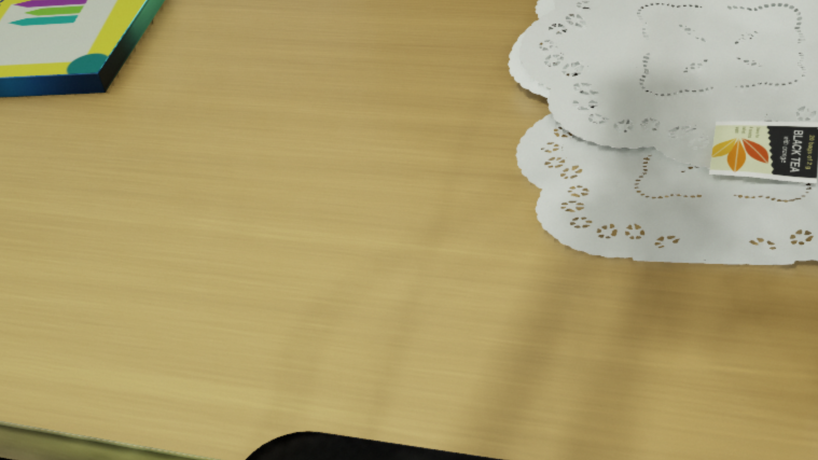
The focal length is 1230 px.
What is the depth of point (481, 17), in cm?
90.5
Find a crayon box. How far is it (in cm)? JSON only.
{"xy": [36, 38], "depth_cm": 93.7}
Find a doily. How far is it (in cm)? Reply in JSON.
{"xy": [777, 52], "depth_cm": 80.4}
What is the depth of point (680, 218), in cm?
68.9
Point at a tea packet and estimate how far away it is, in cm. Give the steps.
Position in the image: (765, 153)
Opposite edges: (713, 144), (817, 153)
Apparent size = √((817 − 713)² + (153 − 144)²) = 104 px
Actual size ≈ 6.0 cm
Depth = focal length × actual size / apparent size = 1230 × 6.0 / 104 = 71.0 cm
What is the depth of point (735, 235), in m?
0.67
